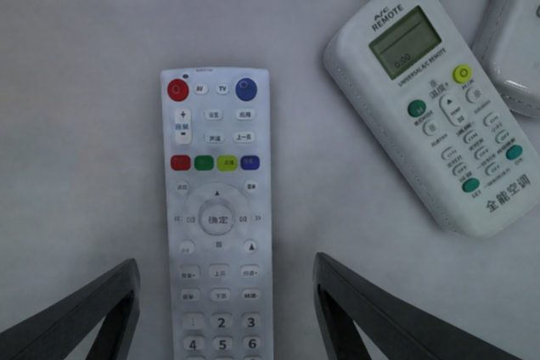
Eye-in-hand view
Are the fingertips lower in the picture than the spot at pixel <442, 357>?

No.

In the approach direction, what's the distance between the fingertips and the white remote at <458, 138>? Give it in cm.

2.8

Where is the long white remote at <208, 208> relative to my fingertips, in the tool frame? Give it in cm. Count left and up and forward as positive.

(0.7, 1.9, 1.8)

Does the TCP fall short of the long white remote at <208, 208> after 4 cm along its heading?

No.

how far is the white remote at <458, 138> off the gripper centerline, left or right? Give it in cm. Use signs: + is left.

-10.7

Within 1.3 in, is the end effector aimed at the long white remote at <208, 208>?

Yes.

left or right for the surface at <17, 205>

left

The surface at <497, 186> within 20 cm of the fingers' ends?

Yes.

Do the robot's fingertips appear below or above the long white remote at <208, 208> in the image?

Below.

